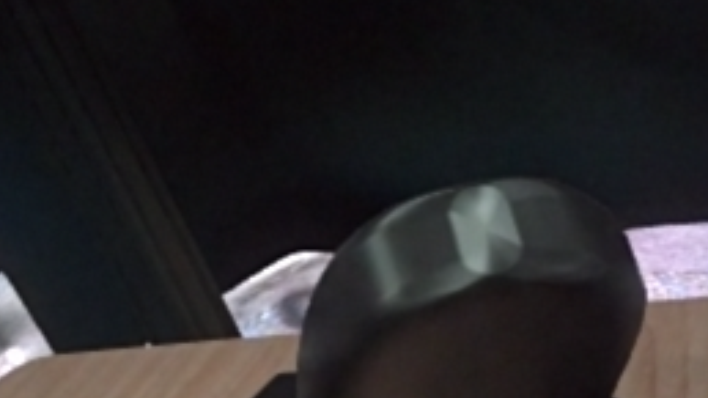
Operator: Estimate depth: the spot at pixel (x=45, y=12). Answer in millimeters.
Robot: The spot at pixel (x=45, y=12) sits about 1507 millimeters away.
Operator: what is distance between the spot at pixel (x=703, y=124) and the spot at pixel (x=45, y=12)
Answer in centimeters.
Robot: Looks like 74.2 centimeters.
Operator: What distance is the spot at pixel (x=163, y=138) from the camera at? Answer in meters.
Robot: The camera is 1.683 meters from the spot at pixel (x=163, y=138).
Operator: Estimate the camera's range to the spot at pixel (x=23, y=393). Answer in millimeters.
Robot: Depth: 665 millimeters.
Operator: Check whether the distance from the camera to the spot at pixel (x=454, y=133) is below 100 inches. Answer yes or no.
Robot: Yes.
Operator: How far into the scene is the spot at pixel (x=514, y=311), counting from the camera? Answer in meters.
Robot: 0.061 meters.
